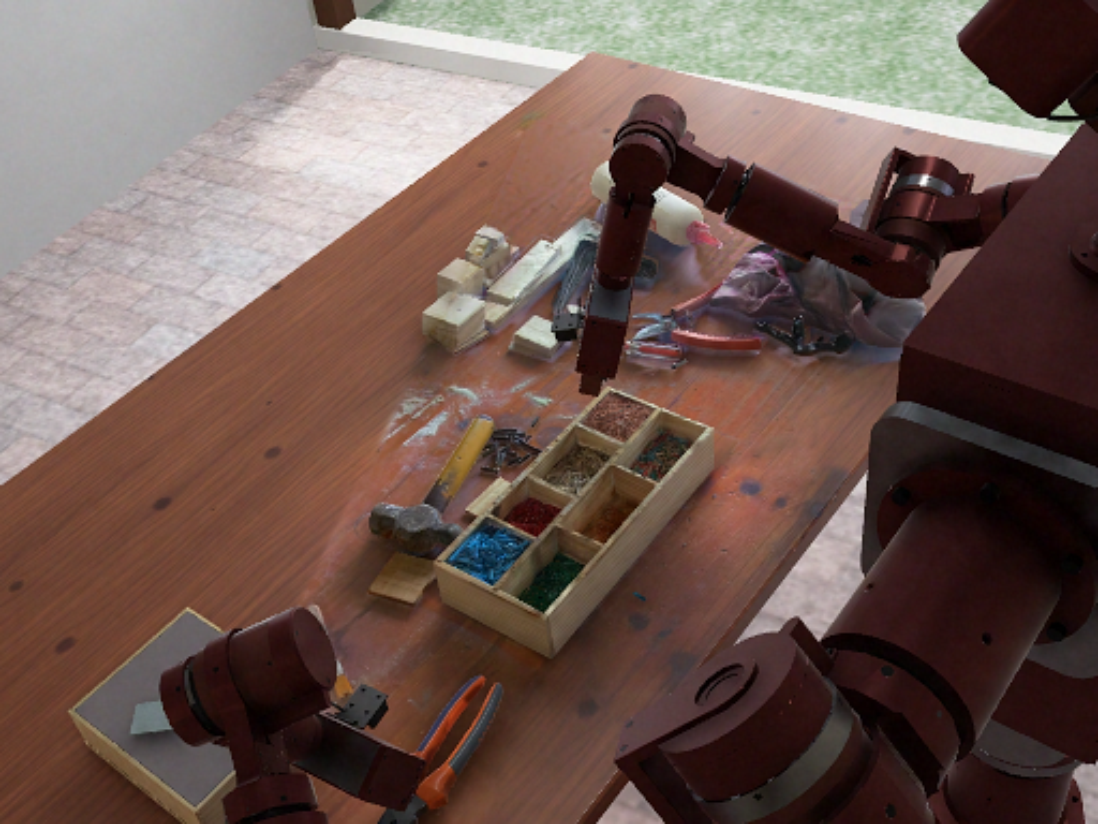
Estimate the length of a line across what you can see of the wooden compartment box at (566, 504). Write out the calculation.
Actual size ≈ 15.3 cm
Endpoints: (525, 470), (632, 561)
Size in pixels = √((632 - 525)² + (561 - 470)²) = 140 px
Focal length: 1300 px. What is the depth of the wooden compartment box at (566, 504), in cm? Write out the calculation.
Distance = focal length × actual size / size in pixels = 1300 × 15.3 / 140 = 142.1 cm
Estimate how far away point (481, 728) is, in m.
1.204
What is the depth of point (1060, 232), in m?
0.817
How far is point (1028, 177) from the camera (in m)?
1.219
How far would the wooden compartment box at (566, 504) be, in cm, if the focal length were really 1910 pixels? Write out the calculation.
Distance = focal length × actual size / size in pixels = 1910 × 15.3 / 140 = 208.7 cm
